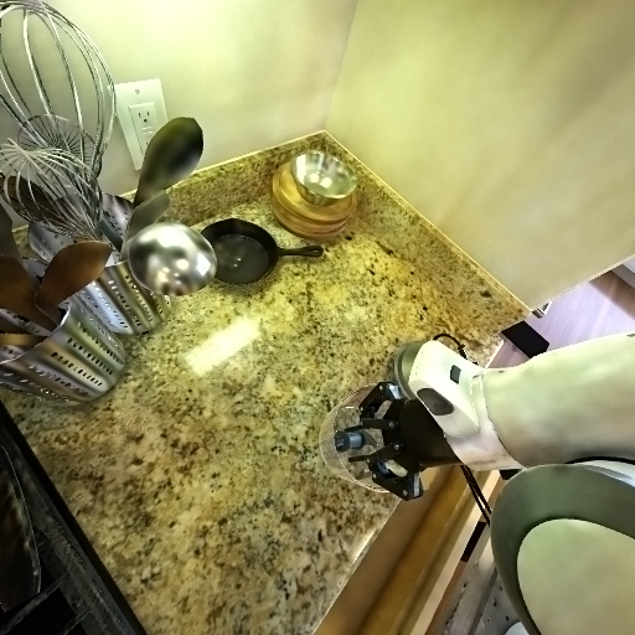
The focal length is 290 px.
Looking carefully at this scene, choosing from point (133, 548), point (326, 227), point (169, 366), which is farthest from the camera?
point (326, 227)

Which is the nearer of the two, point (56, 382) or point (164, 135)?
point (164, 135)

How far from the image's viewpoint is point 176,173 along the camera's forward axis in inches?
13.26

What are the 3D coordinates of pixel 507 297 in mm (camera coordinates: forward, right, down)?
(588, 392, -42)

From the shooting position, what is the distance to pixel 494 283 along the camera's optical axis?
59.7 cm

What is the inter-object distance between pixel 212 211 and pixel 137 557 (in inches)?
22.75

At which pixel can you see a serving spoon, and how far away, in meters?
[173, 145], 0.319 meters

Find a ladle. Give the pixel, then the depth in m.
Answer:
(165, 253), 0.277 m

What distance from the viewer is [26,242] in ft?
1.292

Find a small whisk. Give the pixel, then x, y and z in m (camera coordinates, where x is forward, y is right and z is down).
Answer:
(46,150), at (0.244, -0.232, -0.143)

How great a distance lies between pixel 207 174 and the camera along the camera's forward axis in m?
0.535

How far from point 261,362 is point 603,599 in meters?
0.441

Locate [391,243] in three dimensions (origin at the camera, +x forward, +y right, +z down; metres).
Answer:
(0.716, 0.185, -0.185)

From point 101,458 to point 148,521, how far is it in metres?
0.105

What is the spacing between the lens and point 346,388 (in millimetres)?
517

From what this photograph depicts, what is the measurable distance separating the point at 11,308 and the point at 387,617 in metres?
0.659

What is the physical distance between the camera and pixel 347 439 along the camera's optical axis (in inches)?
15.76

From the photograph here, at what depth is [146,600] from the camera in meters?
0.335

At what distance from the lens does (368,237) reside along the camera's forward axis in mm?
713

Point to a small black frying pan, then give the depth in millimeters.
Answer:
(252, 247), 602 millimeters
